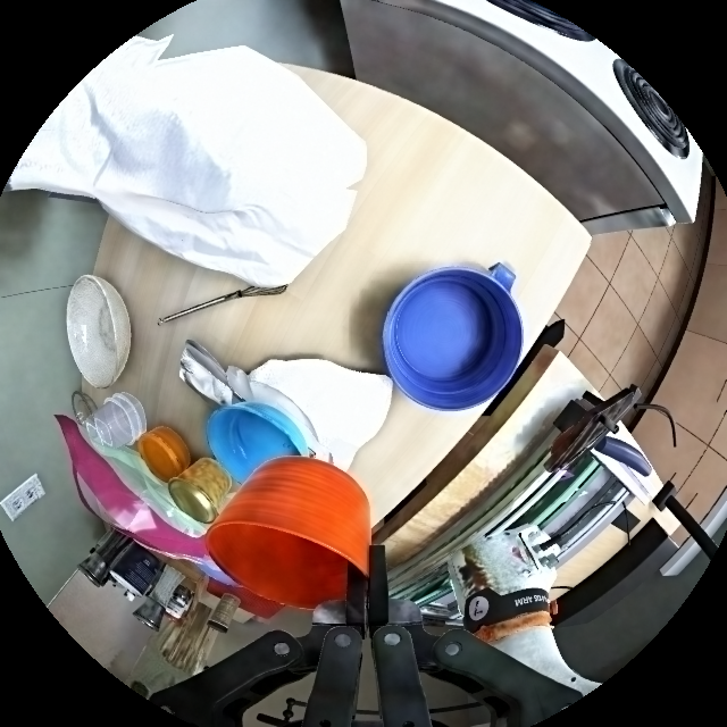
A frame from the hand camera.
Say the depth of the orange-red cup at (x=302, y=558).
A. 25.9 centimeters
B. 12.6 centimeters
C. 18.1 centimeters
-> B. 12.6 centimeters
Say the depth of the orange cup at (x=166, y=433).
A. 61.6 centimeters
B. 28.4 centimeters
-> B. 28.4 centimeters
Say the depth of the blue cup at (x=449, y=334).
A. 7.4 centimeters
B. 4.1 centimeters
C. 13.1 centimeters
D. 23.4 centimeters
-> D. 23.4 centimeters
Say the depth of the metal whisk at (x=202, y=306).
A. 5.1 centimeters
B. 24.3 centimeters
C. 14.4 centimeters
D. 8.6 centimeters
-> B. 24.3 centimeters
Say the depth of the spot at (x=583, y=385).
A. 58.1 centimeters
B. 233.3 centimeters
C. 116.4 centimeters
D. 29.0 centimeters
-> D. 29.0 centimeters
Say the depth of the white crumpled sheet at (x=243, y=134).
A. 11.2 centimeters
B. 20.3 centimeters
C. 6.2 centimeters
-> A. 11.2 centimeters
